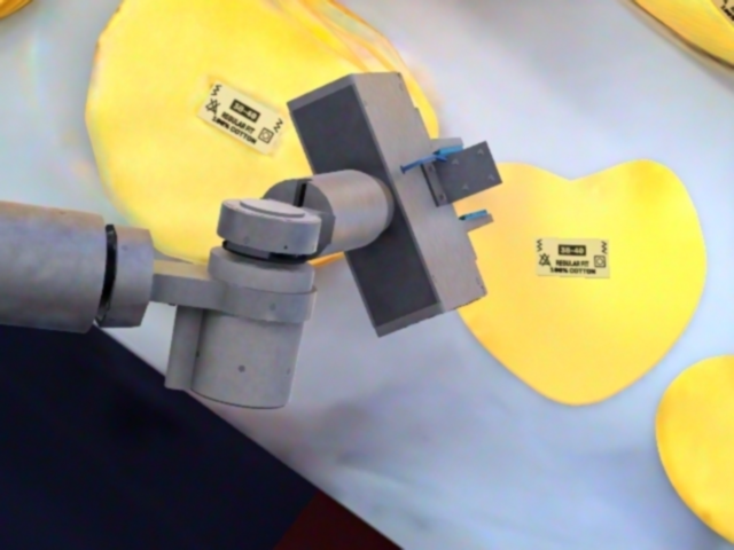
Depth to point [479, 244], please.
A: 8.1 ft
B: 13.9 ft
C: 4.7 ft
C
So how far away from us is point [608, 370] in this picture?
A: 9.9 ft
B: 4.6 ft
B
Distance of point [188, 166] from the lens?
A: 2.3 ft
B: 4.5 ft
B
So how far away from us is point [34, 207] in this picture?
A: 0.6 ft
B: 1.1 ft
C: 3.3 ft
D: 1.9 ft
C
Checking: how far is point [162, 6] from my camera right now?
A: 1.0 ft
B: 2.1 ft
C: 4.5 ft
C
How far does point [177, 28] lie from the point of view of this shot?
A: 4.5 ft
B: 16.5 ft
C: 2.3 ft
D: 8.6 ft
A
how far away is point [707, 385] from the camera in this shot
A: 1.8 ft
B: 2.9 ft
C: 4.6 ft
C
